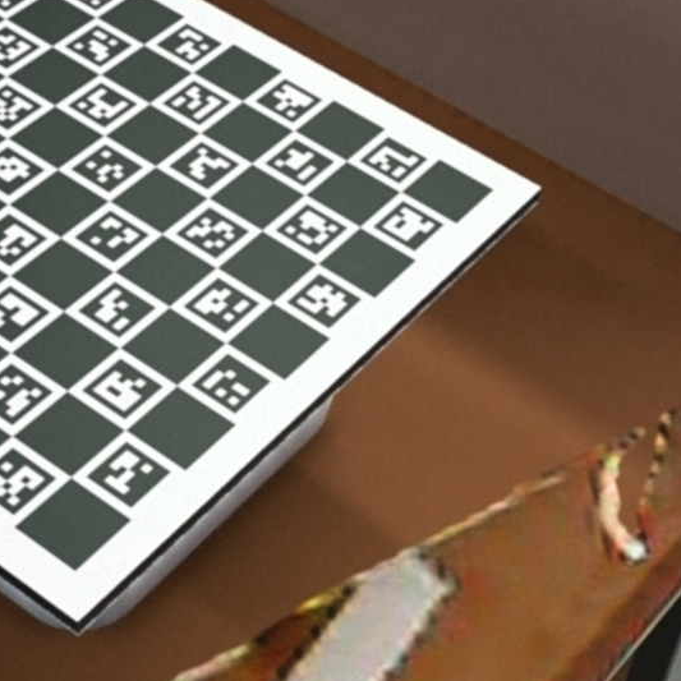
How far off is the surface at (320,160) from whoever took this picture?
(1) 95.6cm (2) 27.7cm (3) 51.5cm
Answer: 3
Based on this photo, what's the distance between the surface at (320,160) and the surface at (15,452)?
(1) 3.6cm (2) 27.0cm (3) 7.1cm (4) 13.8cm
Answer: 4
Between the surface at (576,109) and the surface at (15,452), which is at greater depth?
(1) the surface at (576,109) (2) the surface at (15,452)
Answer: 1
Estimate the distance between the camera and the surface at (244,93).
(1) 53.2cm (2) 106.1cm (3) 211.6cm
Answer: 1
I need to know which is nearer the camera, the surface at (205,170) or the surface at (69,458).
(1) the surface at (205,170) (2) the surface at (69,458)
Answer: 2
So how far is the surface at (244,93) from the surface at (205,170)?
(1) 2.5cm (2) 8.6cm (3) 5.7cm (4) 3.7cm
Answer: 4
